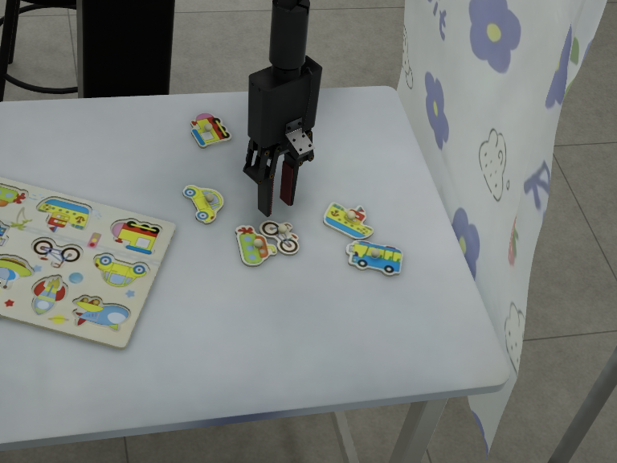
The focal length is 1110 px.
> I'd like the distance from the camera to the spot at x=21, y=131. A rough figure will do.
1.7 metres
> camera distance: the cream wooden vehicle puzzle board seen at x=59, y=277 less than the spot at x=373, y=119? (Y/N)
Y
> Check which of the spot at x=114, y=149 and the spot at x=37, y=72 is farther from the camera.
the spot at x=37, y=72
> Depth estimate for the spot at x=344, y=28, please. A rough figure will do.
3.2 metres
